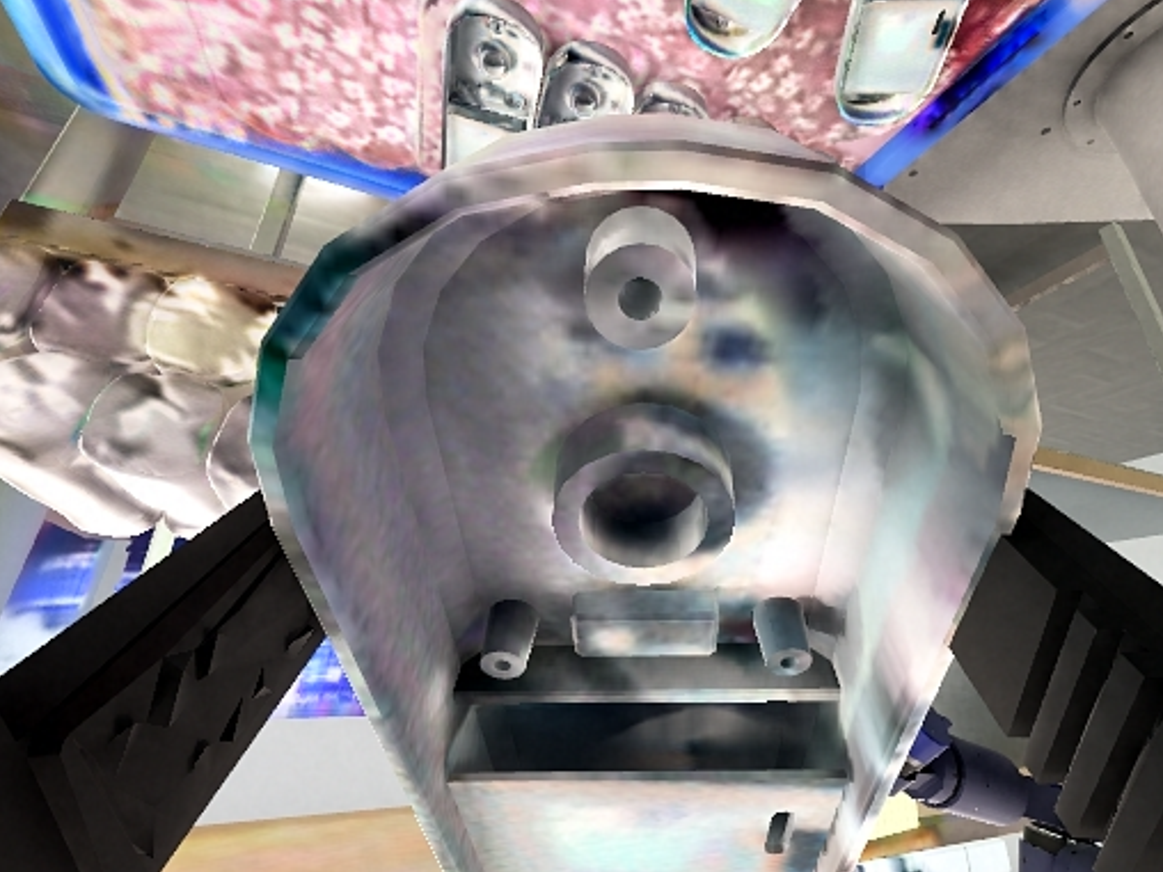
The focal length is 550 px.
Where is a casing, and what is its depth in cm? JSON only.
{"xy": [726, 575], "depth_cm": 8.4}
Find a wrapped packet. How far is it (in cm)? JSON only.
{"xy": [33, 410], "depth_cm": 33.7}
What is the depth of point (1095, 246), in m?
1.452
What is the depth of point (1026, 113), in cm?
74.7
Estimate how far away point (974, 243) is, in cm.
144.6
